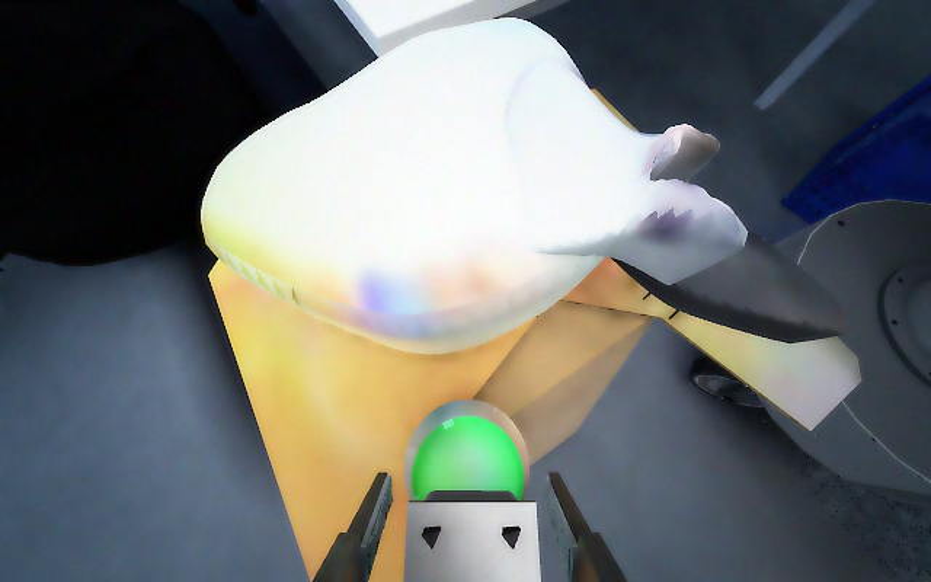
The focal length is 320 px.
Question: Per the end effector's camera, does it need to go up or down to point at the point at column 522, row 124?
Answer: For the jaws to point directly at the point at column 522, row 124, the camera frame direction is up.

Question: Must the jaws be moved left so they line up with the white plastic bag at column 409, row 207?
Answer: Yes

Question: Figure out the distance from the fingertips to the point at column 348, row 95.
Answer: The gap from the gripper tips to the point at column 348, row 95 is around 8.2 inches.

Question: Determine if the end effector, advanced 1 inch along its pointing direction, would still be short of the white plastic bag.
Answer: No

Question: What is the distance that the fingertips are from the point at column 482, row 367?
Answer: The separation between the fingertips and the point at column 482, row 367 measures 5.1 inches.

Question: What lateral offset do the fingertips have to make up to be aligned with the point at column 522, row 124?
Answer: Relative to the jaws, the side-to-side position of the point at column 522, row 124 is 1.0 inches right.

